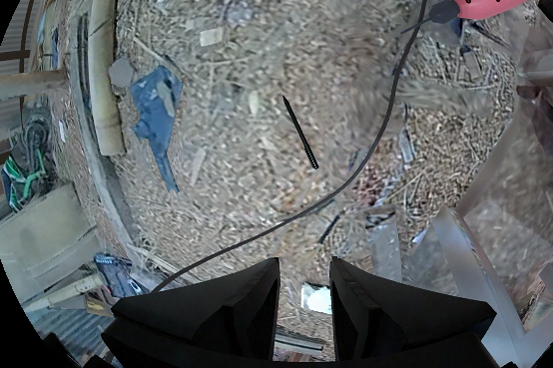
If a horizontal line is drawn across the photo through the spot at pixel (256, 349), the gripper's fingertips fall above it.
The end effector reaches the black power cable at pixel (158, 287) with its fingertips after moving 17.4 centimeters to the left, 11.0 centimeters down and 7.6 centimeters forward.
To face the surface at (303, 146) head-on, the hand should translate 0.6 centimeters to the left and 3.8 centimeters up.
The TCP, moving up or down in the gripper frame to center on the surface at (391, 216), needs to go 7.8 centimeters down.
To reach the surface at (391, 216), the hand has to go right.
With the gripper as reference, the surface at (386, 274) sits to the right.
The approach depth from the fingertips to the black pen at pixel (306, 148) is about 27.3 centimeters.
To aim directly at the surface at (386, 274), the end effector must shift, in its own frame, down.
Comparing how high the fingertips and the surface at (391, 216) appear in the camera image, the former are lower.
